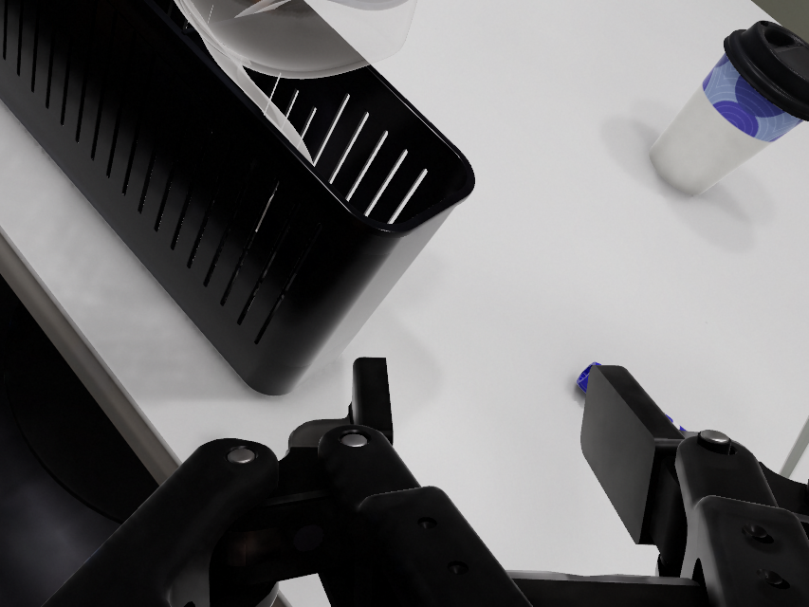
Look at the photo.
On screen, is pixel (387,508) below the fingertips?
Yep.
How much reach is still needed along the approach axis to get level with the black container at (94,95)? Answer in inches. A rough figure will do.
~5 in.
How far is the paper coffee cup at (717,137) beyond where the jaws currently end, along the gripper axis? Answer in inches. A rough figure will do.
~14 in.
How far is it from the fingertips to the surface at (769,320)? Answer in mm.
~403 mm.
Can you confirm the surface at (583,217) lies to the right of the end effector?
Yep.
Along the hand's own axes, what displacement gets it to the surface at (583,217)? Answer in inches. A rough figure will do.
5 in to the right / 1 in down / 12 in forward.
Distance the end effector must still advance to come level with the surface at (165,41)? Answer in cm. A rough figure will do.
~10 cm.
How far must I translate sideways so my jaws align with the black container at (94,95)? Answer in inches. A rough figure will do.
5 in to the left.
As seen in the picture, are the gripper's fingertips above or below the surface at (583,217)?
Below.
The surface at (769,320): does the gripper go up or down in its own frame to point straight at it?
Down.
